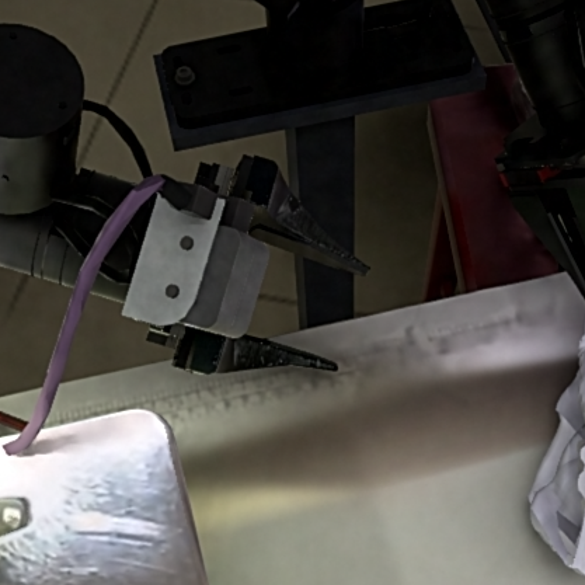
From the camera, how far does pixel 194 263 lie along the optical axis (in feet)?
1.424

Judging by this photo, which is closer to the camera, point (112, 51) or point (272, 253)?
point (272, 253)

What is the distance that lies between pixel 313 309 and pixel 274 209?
16.57 inches

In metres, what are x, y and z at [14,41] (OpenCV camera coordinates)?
(-0.113, -0.102, 0.448)

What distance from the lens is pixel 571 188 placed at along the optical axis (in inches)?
20.77

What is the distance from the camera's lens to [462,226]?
98.9cm

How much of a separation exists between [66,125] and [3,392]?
108.9 centimetres

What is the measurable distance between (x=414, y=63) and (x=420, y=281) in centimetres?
83.9

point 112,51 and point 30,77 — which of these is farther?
point 112,51

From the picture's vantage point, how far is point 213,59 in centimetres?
72.8

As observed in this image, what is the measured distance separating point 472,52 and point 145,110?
110.5 cm

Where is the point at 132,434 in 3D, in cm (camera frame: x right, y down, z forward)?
(-6.9, 6.2, 47.1)

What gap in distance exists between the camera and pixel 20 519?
44.9 centimetres

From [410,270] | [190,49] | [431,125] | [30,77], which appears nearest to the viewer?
[30,77]

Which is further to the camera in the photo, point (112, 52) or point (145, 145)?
point (112, 52)

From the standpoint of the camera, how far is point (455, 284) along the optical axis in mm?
1326

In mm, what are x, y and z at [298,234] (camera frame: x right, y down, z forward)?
(3, -28, 539)

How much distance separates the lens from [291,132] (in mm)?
774

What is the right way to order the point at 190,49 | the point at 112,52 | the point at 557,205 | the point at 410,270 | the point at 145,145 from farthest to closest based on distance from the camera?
the point at 112,52, the point at 145,145, the point at 410,270, the point at 190,49, the point at 557,205

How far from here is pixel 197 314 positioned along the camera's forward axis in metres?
0.432

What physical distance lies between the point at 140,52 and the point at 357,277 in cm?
58.6

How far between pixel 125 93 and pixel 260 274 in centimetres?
139.9

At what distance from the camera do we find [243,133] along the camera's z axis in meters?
0.714
